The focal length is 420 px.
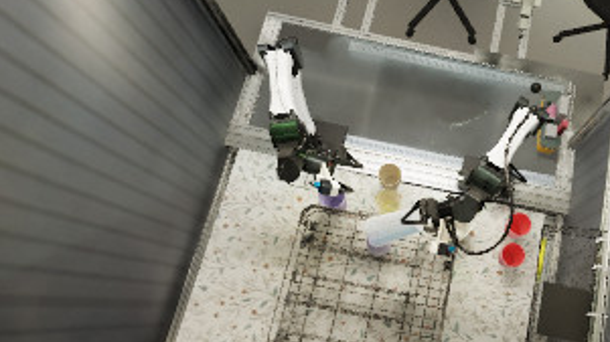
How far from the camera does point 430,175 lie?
1437mm

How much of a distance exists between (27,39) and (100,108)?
7.82 inches

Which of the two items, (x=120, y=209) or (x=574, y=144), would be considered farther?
(x=574, y=144)

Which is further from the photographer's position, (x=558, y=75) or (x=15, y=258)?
(x=558, y=75)

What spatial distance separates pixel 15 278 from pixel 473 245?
113.5 centimetres

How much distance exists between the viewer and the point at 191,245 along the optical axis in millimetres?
1545

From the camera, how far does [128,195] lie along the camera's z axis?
4.019ft

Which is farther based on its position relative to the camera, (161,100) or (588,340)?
(161,100)

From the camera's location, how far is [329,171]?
1.149 metres

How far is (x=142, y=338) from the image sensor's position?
1.389 metres

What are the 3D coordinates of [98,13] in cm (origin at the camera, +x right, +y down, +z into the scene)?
(-37.8, -30.7, 106.3)

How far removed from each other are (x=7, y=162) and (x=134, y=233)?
0.390 m

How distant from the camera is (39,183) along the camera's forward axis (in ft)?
3.262

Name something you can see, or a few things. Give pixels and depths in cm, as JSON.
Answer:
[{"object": "dark flat square", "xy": [566, 322], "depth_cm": 91.2}]

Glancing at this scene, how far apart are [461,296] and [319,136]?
702 millimetres

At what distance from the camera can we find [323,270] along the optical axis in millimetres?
1411

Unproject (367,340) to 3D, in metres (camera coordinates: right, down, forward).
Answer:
(0.207, 0.551, 1.297)

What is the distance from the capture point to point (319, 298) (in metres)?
1.345
